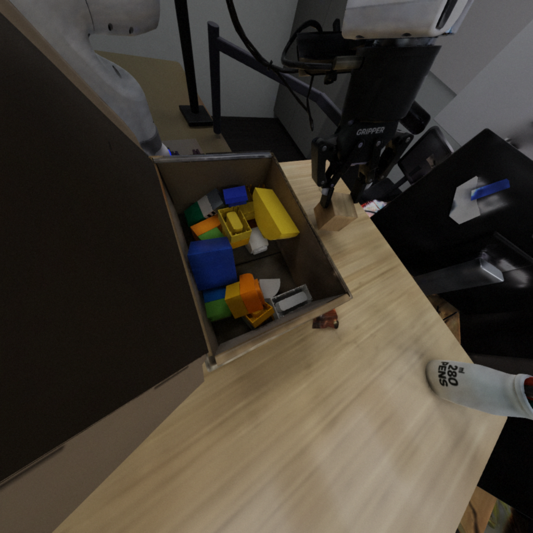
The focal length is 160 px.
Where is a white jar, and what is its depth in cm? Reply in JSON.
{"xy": [473, 386], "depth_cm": 22.7}
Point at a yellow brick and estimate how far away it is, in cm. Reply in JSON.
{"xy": [238, 228], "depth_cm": 22.1}
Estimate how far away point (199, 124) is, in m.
0.692
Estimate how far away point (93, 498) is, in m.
0.148
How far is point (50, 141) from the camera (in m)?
0.077
